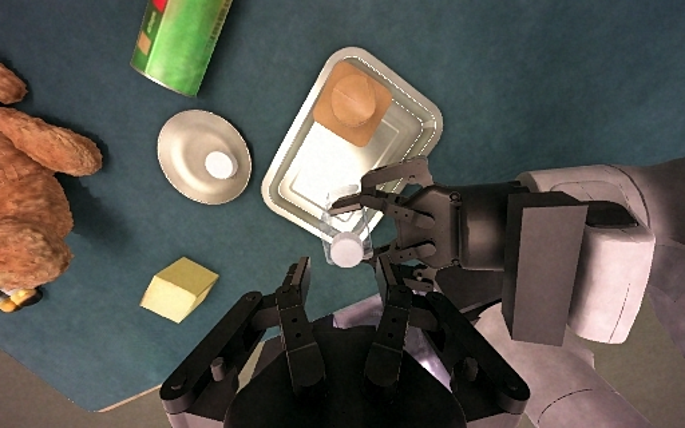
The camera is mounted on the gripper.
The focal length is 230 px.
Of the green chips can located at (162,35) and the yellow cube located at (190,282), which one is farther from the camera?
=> Between the green chips can located at (162,35) and the yellow cube located at (190,282), the one that lies farther from the camera is the yellow cube.
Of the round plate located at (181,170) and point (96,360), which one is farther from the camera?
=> Between the round plate located at (181,170) and point (96,360), the one that lies farther from the camera is point (96,360).
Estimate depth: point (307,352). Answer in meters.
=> The estimated depth of point (307,352) from the camera is 0.088 m.
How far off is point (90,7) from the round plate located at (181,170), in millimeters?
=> The round plate located at (181,170) and point (90,7) are 211 mm apart.
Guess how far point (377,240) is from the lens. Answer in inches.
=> From the viewpoint of this photo, point (377,240) is 15.0 in away.
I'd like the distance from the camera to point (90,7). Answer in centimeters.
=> Measured from the camera, point (90,7) is 28.0 cm away.
